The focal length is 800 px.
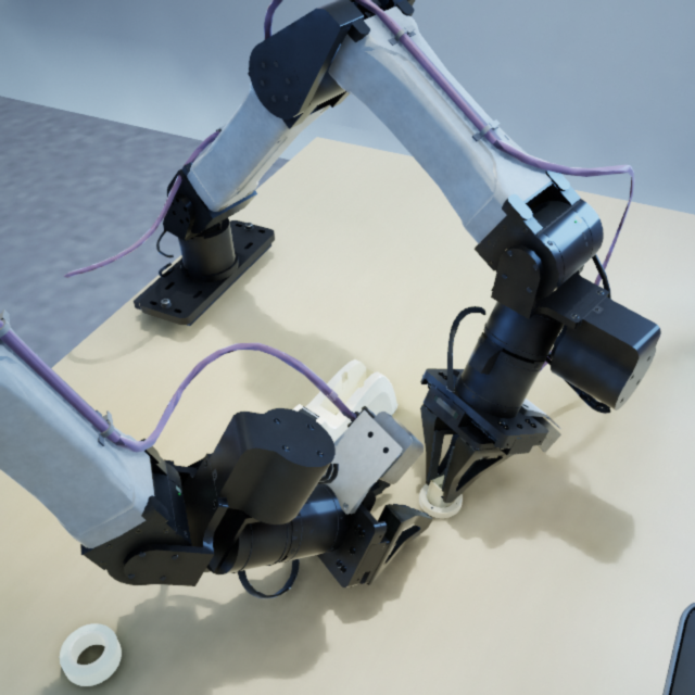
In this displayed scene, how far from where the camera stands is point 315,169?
1.219m

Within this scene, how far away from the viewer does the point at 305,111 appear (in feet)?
2.193

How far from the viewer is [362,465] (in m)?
0.621

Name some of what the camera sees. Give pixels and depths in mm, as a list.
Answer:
- white tape roll (70, 662): 612 mm
- tape core (444, 512): 718 mm

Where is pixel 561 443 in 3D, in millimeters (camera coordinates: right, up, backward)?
(210, -94, -786)

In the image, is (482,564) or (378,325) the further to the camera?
(378,325)

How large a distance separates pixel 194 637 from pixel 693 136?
78.12 inches

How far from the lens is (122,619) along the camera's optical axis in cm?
65.8

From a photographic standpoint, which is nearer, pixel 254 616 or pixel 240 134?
pixel 254 616

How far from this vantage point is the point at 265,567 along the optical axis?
2.268 feet

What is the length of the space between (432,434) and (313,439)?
172 mm

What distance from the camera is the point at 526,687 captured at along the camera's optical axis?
0.603 metres

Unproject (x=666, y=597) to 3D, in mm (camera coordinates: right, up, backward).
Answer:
(260, -204, -656)

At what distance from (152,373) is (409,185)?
19.59 inches

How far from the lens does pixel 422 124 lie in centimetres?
59.7

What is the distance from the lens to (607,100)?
2184 millimetres

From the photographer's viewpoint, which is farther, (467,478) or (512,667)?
(467,478)

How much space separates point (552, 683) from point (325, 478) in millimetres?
240
